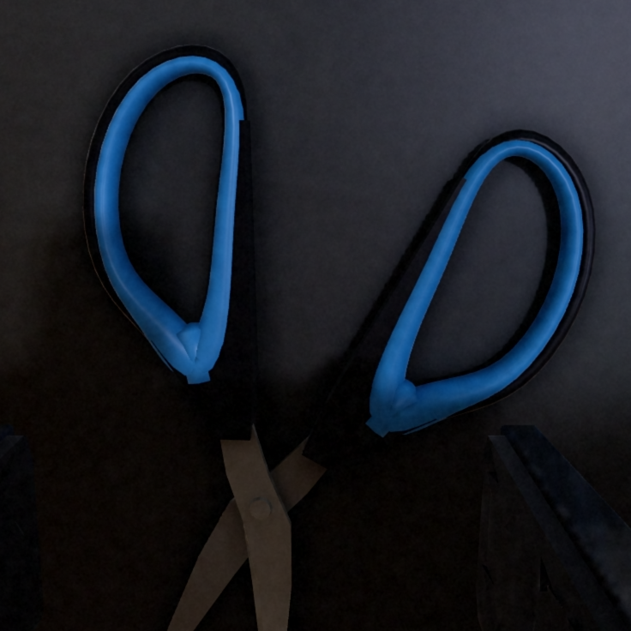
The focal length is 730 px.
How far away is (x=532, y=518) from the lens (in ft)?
0.218

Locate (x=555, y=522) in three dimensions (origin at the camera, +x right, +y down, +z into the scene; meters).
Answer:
(0.021, 0.018, 0.065)

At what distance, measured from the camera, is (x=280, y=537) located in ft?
0.543

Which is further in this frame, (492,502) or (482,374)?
(482,374)

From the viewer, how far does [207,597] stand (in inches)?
6.82

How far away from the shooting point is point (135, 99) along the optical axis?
143 mm

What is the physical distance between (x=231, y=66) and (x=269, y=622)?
124mm

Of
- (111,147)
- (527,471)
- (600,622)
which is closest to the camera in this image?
(600,622)

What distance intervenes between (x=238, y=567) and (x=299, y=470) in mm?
29

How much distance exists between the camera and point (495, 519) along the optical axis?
0.259 ft

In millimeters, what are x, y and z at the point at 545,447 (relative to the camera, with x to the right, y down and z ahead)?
(25, 14, 79)

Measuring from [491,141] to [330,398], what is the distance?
61 millimetres

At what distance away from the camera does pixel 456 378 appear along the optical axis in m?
0.154

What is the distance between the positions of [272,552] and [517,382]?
0.067 metres

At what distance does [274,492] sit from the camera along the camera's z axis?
16.3cm

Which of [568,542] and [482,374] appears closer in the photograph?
[568,542]

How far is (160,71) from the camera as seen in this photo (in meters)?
0.141

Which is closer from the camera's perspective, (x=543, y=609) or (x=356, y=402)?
(x=543, y=609)

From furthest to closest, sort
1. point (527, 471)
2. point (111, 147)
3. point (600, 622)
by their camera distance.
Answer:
point (111, 147)
point (527, 471)
point (600, 622)

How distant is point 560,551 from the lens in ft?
0.198

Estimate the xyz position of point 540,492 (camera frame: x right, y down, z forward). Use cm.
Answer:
(2.2, 1.7, 7.1)

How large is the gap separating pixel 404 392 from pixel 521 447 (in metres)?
0.073

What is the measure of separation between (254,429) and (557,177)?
0.081 meters
